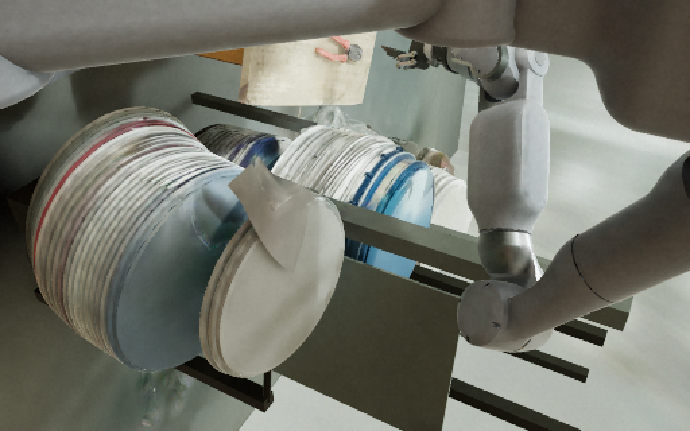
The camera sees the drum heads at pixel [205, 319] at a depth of 82.8 cm.
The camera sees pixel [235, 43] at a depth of 48.3 cm.
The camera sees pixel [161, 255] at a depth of 87.4 cm.
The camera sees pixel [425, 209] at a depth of 139.2 cm.
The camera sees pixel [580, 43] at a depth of 50.4 cm.
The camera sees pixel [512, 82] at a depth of 85.5 cm.
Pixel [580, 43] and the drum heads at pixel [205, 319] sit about 57.7 cm from each other.
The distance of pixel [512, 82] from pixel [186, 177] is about 48.6 cm.
